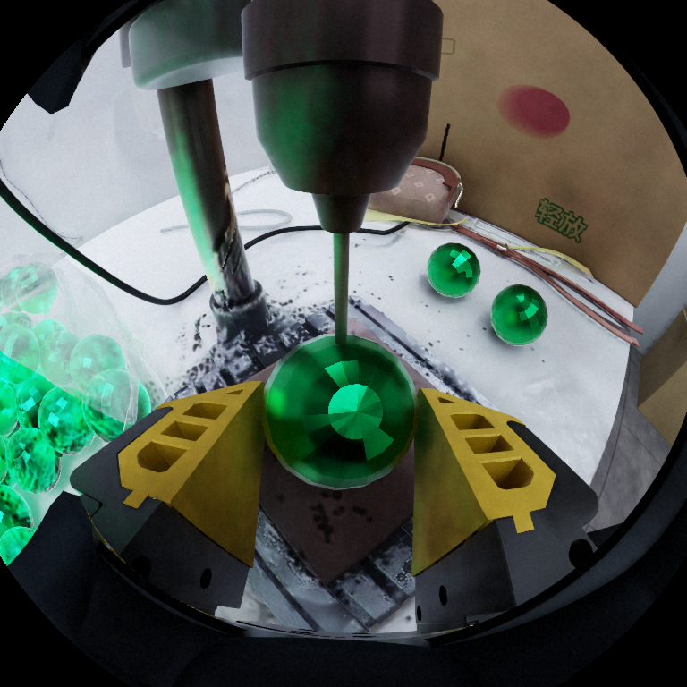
Checking the green ball near (x=321, y=408) against pixel (x=411, y=483), the one with less depth is the green ball near (x=321, y=408).
Pixel (x=310, y=538) sits 10cm from the camera.
Of the reddish-brown strap near (x=532, y=267) and pixel (x=487, y=423), the camera is closer to pixel (x=487, y=423).
distance from the reddish-brown strap near (x=532, y=267) to pixel (x=487, y=423) is roughly 32cm
